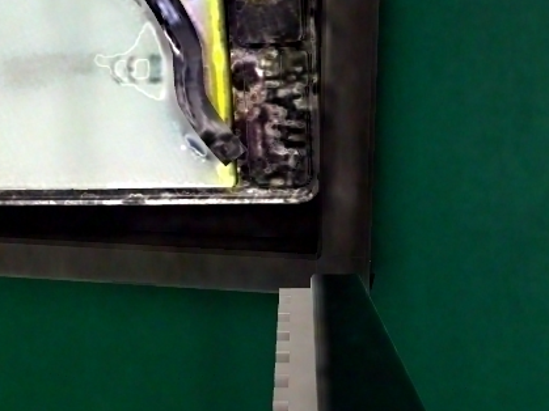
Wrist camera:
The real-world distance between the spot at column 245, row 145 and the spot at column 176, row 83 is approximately 2.4 cm.
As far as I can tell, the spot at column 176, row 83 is 20.7 cm from the camera.
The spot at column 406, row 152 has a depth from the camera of 22.3 cm.
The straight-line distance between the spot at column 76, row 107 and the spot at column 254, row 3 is 5.5 cm.
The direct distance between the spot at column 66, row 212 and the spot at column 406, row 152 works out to 9.6 cm.
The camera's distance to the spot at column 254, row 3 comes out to 20.5 cm.
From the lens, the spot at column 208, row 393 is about 25.1 cm away.
